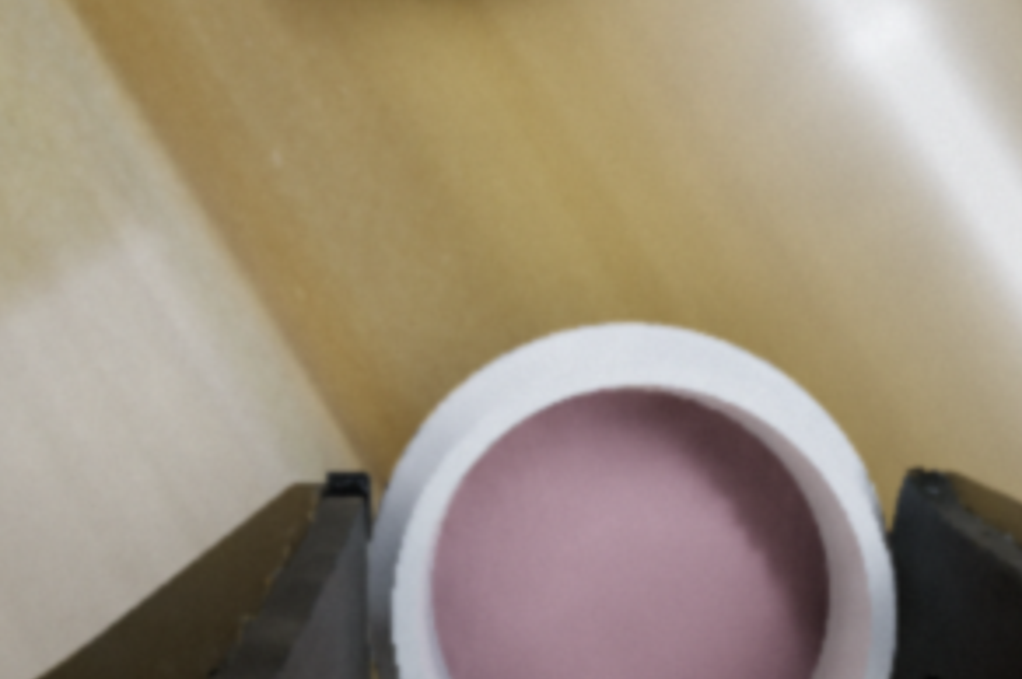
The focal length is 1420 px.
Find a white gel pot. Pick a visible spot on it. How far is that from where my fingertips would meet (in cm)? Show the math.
Where the fingertips would meet: at (625, 556), depth ~ 9.5 cm
White gel pot: at (649, 568), depth ~ 9.1 cm
Forward = object depth - fingertip depth = 9.1 - 9.5 = -0.4 cm
Right of the fingertips ~ 0.1 cm
Down from the fingertips ~ 0.0 cm
Straight-line distance = sqrt(forward**2 + right**2 + down**2) = sqrt((-0.4)**2 + 0.1**2 + 0.0**2) = 0.4 cm
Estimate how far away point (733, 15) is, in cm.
13.9
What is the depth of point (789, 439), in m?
0.082
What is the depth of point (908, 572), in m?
0.087
